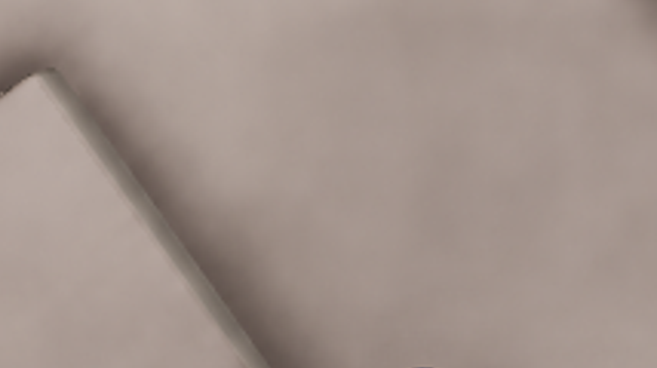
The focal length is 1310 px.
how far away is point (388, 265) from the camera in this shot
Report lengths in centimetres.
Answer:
14.6
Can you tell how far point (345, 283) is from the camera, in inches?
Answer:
5.7
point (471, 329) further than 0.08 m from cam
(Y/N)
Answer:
Y.
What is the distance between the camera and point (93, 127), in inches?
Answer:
5.6
